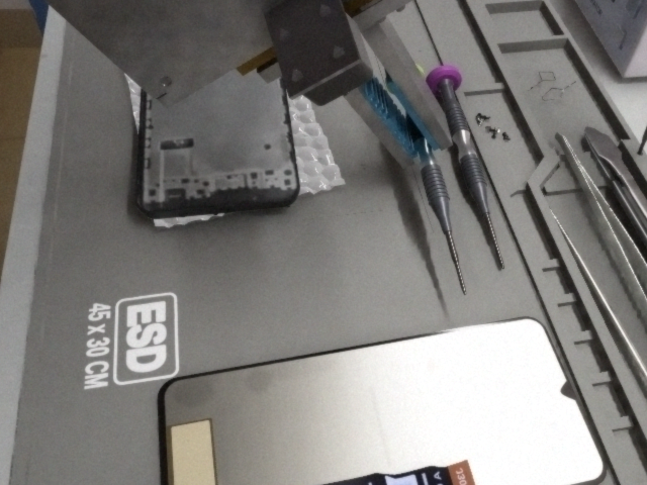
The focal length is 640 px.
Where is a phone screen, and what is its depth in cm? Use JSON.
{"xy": [458, 456], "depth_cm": 23.7}
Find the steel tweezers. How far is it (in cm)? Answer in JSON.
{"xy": [595, 201], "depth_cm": 30.5}
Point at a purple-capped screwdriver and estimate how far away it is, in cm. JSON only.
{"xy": [446, 85], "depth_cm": 34.4}
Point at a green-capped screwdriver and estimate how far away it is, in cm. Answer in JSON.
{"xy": [430, 184], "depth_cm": 28.7}
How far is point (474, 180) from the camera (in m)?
0.31
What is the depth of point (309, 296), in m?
0.28
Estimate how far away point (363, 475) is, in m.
0.23
